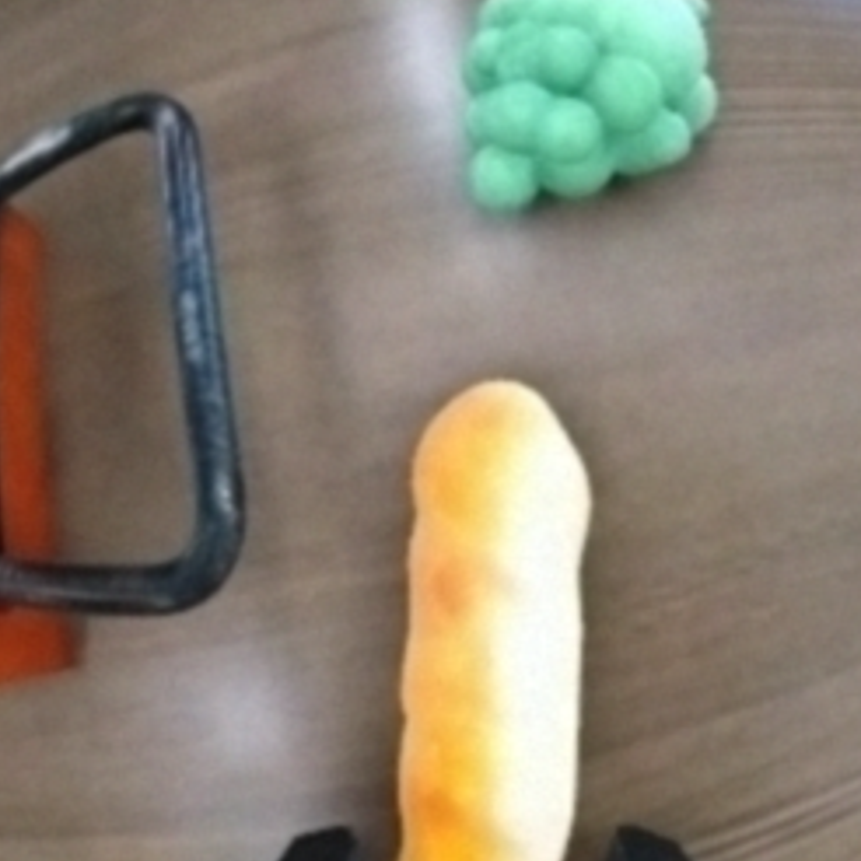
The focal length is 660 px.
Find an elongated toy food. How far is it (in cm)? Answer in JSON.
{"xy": [474, 831], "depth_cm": 9.6}
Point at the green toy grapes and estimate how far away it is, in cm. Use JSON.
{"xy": [631, 64], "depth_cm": 10.9}
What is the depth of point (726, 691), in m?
0.124
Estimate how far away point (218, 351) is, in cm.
9.8
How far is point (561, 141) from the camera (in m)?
0.114
